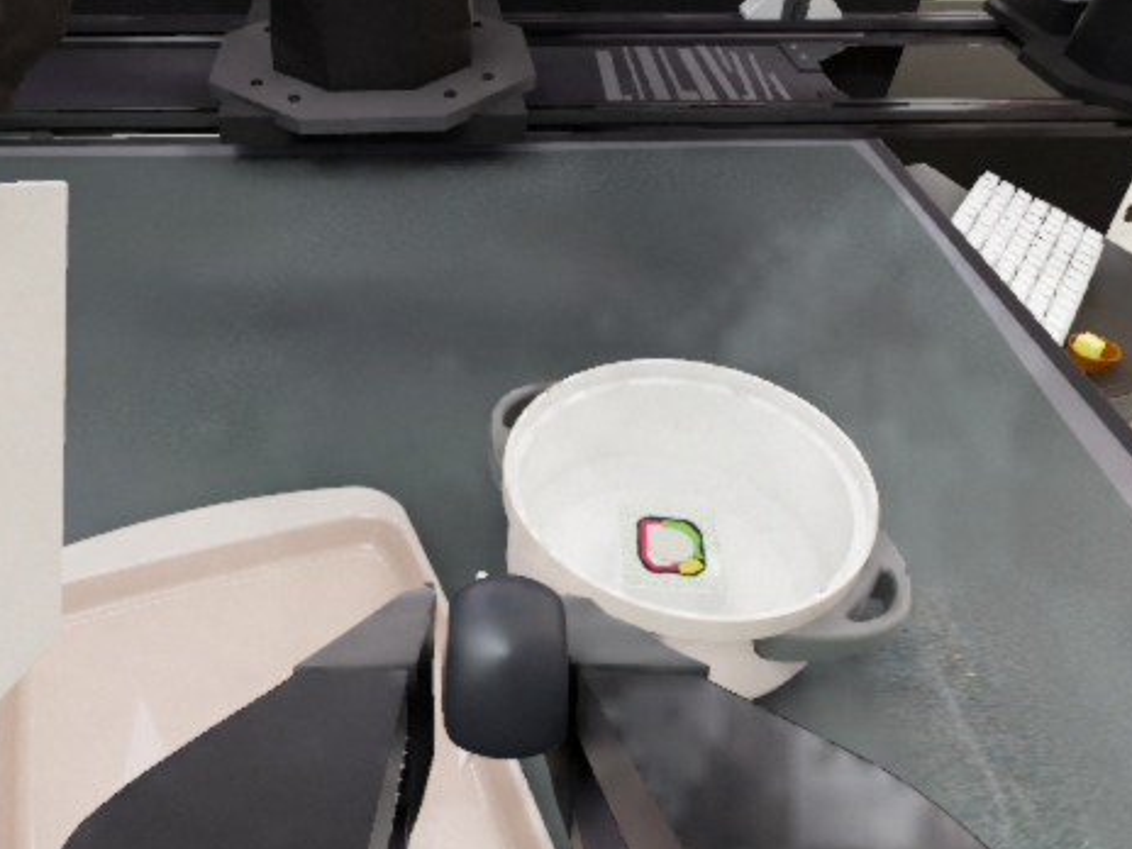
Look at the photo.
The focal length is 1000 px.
The kitchen knife — real length? (in centimeters) No need to be exact. Leave out the unit. -> 2
Before the grasp: does the kitchen knife fit within a 3 cm grip aperture? Return a boolean. -> True
If I'm looking through this camera, how far away is the kitchen knife? (in centimeters) No need to be exact. Leave out the unit. -> 10
